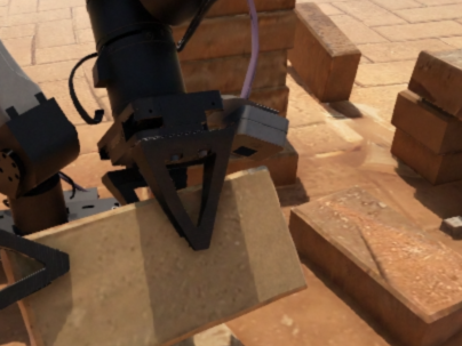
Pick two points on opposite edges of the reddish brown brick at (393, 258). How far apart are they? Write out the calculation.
Physical size ≈ 11.0 cm
Endpoints: (360, 307), (416, 224)
Size in the image = sqrt((416 - 360)^2 + (307 - 224)^2) = 100 px
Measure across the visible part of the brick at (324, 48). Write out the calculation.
Physical size ≈ 10.9 cm
Endpoints: (298, 73), (343, 32)
Size in the image = sqrt((343 - 298)^2 + (73 - 32)^2) = 61 px
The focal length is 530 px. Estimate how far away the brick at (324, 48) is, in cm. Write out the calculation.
Depth = focal length * physical size / size in the image = 530 * 10.9 / 61 = 94.7 cm
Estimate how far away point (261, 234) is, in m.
0.383
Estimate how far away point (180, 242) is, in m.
0.360
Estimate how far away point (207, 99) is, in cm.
35.3
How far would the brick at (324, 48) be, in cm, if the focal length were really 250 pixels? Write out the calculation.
Depth = focal length * physical size / size in the image = 250 * 10.9 / 61 = 44.7 cm
